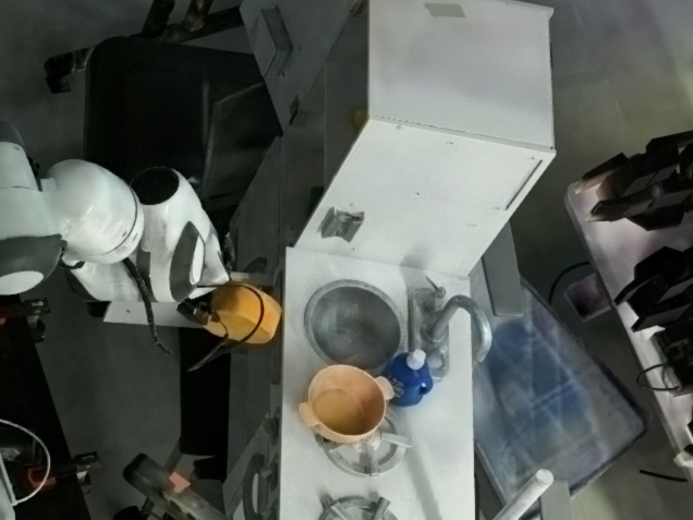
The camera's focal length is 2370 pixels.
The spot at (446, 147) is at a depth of 3.41 m.
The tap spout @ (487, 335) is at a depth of 3.51 m.
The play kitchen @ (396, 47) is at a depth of 3.42 m.
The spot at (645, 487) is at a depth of 4.67 m.
